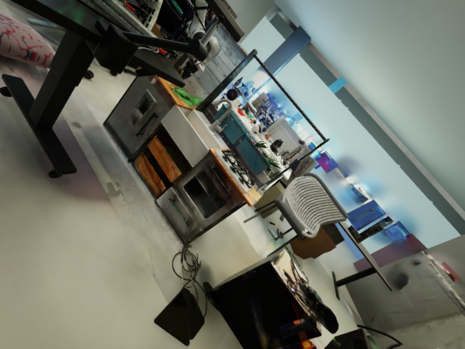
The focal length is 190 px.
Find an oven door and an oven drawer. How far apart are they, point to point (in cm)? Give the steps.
Oven door: pixel (215, 186), depth ≈ 108.3 cm
Oven drawer: pixel (181, 214), depth ≈ 114.2 cm
Offset in the image plane ≈ 27.7 cm
Depth offset = 114.2 - 108.3 = 5.9 cm
Distance = √(offset in the image plane² + depth offset²) = √(27.7² + 5.9²) = 28.3 cm
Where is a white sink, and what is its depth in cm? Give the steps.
Pixel: (191, 145)
Edges: (167, 112), (201, 159)
Size in pixels = √((201 - 167)² + (159 - 112)²) = 58 px
Physical size ≈ 35.3 cm
Depth = focal length × physical size / size in pixels = 190 × 35.3 / 58 = 115.6 cm
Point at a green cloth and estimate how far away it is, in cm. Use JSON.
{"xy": [181, 93], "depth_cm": 116.0}
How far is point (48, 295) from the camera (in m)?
0.652
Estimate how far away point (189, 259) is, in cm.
119.6
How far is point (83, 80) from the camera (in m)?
1.468
